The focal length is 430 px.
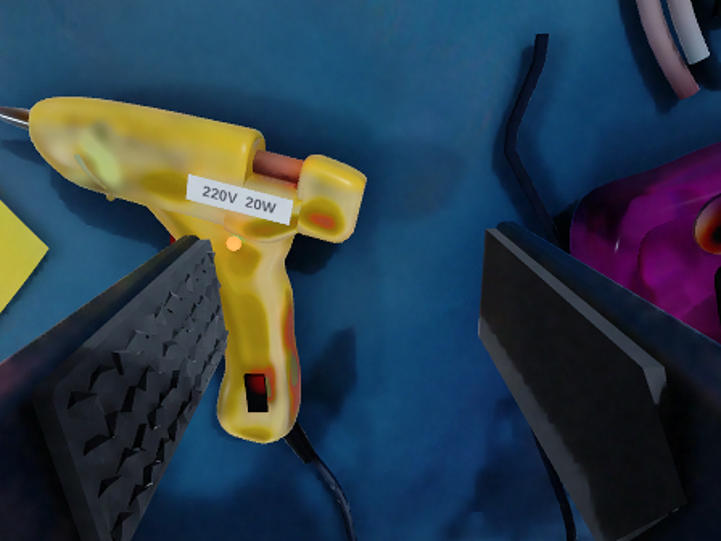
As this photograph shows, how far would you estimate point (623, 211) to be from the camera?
4.49 inches

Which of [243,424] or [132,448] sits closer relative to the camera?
[132,448]

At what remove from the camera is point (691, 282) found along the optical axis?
0.377 feet

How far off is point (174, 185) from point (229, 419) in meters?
0.084

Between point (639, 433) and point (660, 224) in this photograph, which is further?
point (660, 224)

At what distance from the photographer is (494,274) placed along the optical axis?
8.1cm

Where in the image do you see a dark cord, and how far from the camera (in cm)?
(523, 103), 12.7 cm

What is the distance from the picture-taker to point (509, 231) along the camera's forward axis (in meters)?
0.080

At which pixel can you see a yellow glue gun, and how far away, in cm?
[153,150], 12.0 cm

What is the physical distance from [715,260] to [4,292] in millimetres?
240

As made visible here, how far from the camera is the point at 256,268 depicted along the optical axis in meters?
0.134

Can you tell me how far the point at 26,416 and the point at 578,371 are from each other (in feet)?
0.192

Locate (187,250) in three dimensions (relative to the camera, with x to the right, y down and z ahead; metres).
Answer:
(-0.032, -0.004, 0.077)

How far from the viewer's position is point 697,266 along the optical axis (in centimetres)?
11.3

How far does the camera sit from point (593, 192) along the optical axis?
132 millimetres

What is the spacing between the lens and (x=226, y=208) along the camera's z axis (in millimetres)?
125

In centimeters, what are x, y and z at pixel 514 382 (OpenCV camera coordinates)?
(2.6, 1.9, 7.3)

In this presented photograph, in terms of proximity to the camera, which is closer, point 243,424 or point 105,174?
point 105,174

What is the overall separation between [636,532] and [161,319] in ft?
0.204
